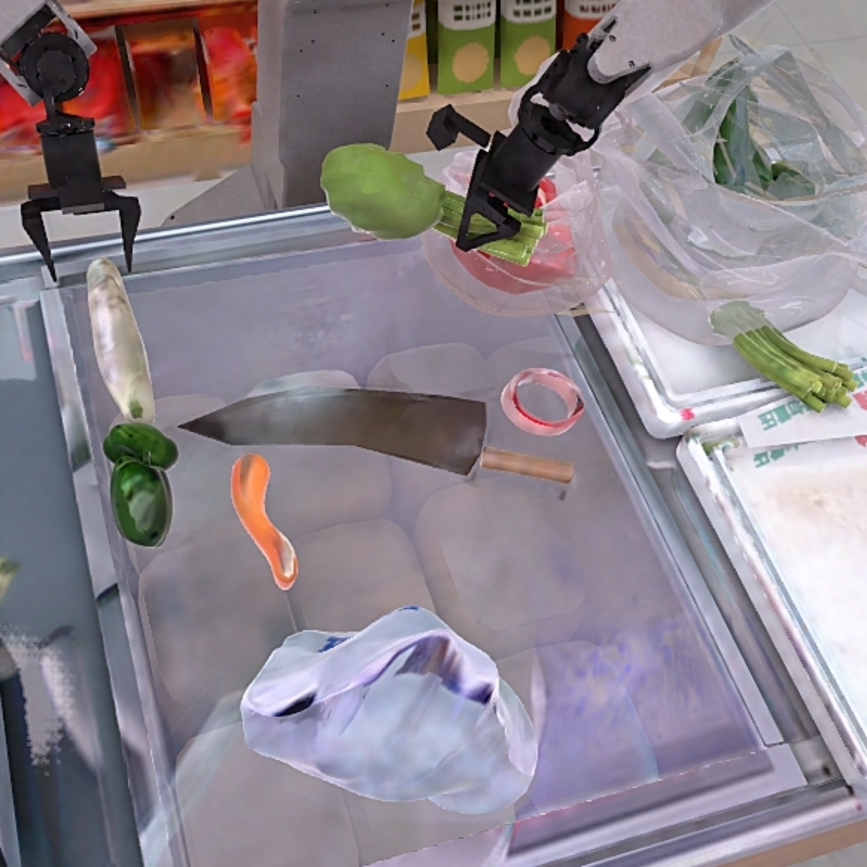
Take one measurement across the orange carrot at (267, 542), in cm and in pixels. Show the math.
Actual size ≈ 16.7 cm
Endpoints: (241, 456), (282, 589)
Size in pixels = √((282 − 241)² + (589 − 456)²) = 139 px
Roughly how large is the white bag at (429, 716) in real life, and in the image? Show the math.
Actual size ≈ 29.3 cm
Endpoints: (272, 653), (537, 760)
Size in pixels = √((537 − 272)² + (760 − 653)²) = 286 px
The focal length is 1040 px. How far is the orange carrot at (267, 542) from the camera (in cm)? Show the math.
Depth = focal length × actual size ÷ size in pixels = 1040 × 16.7 ÷ 139 = 124.9 cm
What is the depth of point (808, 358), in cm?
133.9
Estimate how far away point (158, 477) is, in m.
1.160
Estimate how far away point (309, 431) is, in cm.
130.6
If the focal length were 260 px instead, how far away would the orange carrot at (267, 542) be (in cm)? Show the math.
Depth = focal length × actual size ÷ size in pixels = 260 × 16.7 ÷ 139 = 31.2 cm
